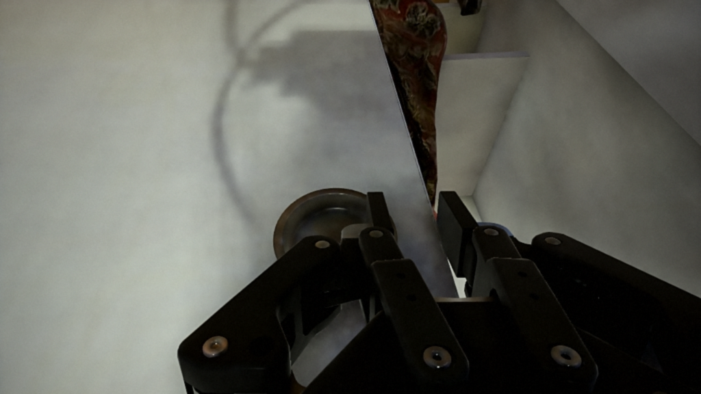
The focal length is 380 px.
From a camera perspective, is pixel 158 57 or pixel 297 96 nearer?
pixel 297 96

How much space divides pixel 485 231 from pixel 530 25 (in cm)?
66.6

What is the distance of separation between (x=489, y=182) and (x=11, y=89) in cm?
81.5

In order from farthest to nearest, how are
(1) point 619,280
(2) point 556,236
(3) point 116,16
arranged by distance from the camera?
(3) point 116,16 > (2) point 556,236 > (1) point 619,280

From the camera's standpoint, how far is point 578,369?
7.1 cm

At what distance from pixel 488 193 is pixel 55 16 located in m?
0.799

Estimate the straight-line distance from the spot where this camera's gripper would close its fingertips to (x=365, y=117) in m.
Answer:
0.071

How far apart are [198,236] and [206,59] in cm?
14.2

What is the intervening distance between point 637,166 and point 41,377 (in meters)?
0.567

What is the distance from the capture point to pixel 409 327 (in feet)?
0.268

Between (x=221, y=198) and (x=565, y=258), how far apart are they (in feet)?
0.467

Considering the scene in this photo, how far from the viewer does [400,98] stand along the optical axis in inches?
26.00

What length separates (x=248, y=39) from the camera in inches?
10.63

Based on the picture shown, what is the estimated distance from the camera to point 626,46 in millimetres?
440

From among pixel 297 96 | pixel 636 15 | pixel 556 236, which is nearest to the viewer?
pixel 556 236

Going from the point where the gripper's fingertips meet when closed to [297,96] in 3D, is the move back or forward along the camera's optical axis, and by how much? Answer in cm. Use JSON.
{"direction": "forward", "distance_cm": 5.5}

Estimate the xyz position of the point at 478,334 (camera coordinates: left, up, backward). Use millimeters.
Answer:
(-30, -32, -88)

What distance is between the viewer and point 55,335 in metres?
0.137

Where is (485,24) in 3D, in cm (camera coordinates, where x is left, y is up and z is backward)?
(-29.1, 37.3, -82.1)

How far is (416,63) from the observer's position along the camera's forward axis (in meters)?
0.624

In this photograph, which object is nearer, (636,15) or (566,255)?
(566,255)

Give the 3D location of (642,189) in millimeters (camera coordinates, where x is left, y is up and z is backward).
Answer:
(-349, 9, -453)

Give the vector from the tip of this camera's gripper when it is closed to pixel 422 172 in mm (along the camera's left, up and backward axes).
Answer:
(-86, 46, -426)

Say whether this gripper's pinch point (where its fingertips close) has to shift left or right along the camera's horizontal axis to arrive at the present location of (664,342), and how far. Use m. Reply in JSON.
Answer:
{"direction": "right", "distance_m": 0.046}

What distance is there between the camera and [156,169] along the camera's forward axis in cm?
18.9

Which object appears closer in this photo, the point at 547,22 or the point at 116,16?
the point at 116,16

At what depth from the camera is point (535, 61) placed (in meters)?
0.648
